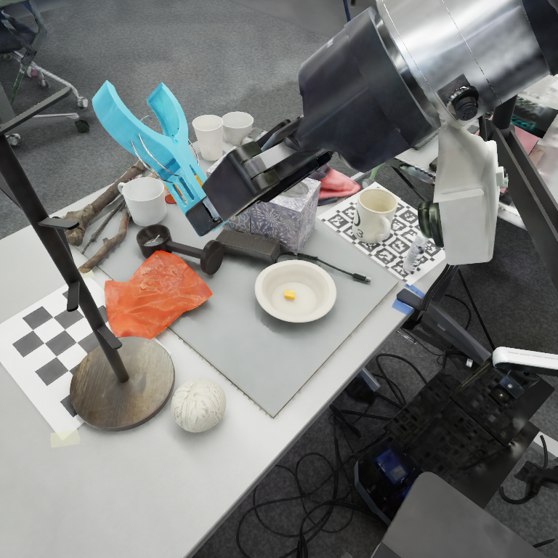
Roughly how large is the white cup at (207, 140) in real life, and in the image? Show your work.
True span: about 11.6 cm
Edge pixels: (207, 114), (207, 160)
Span in the image = 160 - 114 = 46 px
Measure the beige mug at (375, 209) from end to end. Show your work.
True span: about 12.4 cm
Edge pixels: (369, 243), (380, 188)
Span in the image = sqrt((380 - 369)^2 + (243 - 188)^2) = 56 px
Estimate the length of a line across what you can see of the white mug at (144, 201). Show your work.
True span: about 8.2 cm
Edge pixels: (127, 206), (164, 196)
Span in the image = sqrt((164 - 127)^2 + (206 - 196)^2) = 38 px
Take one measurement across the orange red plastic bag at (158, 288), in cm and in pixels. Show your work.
True span: about 18.4 cm
Edge pixels: (109, 324), (189, 266)
Span in the image = sqrt((189 - 109)^2 + (324 - 266)^2) = 99 px
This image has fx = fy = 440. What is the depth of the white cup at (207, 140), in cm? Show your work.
Depth = focal length * true span / span in the image = 440 * 11.6 / 46 = 111.0 cm
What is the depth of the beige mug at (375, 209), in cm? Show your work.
Depth = focal length * true span / span in the image = 440 * 12.4 / 56 = 97.4 cm
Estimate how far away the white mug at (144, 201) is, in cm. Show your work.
Depth = focal length * true span / span in the image = 440 * 8.2 / 38 = 94.9 cm
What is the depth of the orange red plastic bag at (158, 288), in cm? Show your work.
Depth = focal length * true span / span in the image = 440 * 18.4 / 99 = 81.8 cm
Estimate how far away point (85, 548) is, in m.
0.593
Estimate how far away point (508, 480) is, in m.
1.387
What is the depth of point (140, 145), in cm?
31.3
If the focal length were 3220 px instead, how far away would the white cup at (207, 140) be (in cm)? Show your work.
Depth = focal length * true span / span in the image = 3220 * 11.6 / 46 = 812.0 cm
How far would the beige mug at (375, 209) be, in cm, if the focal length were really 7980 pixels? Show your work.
Depth = focal length * true span / span in the image = 7980 * 12.4 / 56 = 1767.0 cm
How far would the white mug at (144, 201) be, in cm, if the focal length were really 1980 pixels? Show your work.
Depth = focal length * true span / span in the image = 1980 * 8.2 / 38 = 427.3 cm
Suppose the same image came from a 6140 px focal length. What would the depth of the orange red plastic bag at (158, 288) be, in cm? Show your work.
Depth = focal length * true span / span in the image = 6140 * 18.4 / 99 = 1141.2 cm
